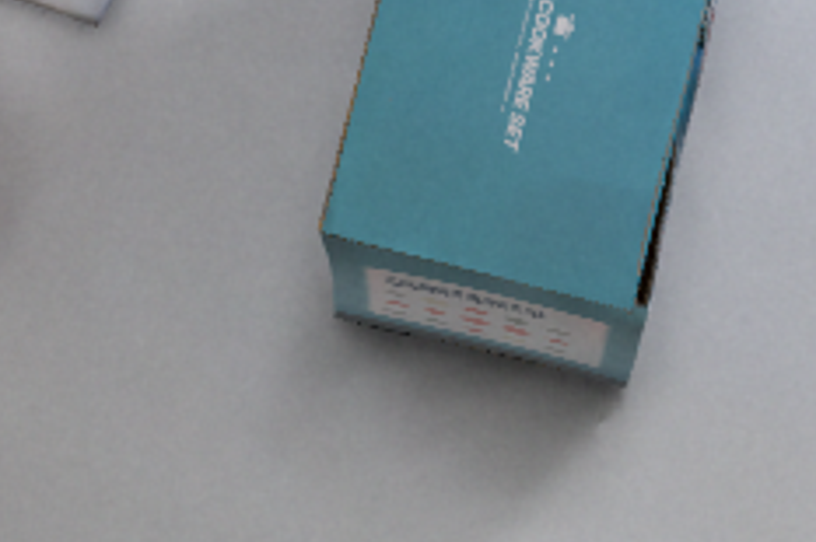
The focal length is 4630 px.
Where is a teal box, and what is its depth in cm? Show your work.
Location: (485, 5)
Edges: (368, 41), (689, 118)
Span in the image = √((689 − 368)² + (118 − 41)²) = 330 px
True span ≈ 15.4 cm
Depth = focal length × true span / span in the image = 4630 × 15.4 / 330 = 216.1 cm
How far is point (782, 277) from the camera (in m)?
2.309
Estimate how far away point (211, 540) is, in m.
2.257
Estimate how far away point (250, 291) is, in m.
2.288
